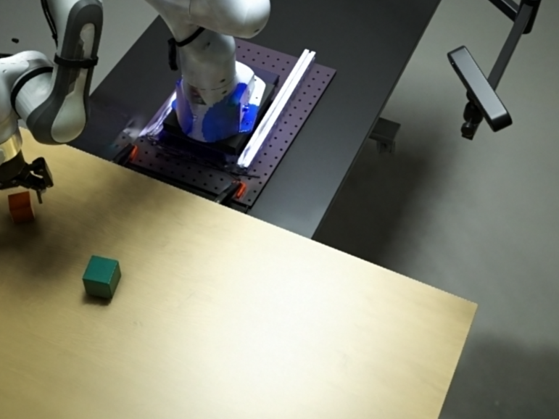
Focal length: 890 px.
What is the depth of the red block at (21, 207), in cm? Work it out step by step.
Physical size ≈ 5.4 cm
Opposite edges: (18, 192), (24, 220)
Apparent size = sqrt((24 - 18)^2 + (220 - 192)^2) = 29 px
Depth = focal length * physical size / apparent size = 890 * 5.4 / 29 = 165.7 cm
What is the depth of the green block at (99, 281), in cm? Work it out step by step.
Physical size ≈ 6.9 cm
Opposite edges: (97, 295), (105, 258)
Apparent size = sqrt((105 - 97)^2 + (295 - 258)^2) = 38 px
Depth = focal length * physical size / apparent size = 890 * 6.9 / 38 = 161.6 cm
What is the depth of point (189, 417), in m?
1.432
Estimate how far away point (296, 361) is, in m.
1.504
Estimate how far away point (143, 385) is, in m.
1.465
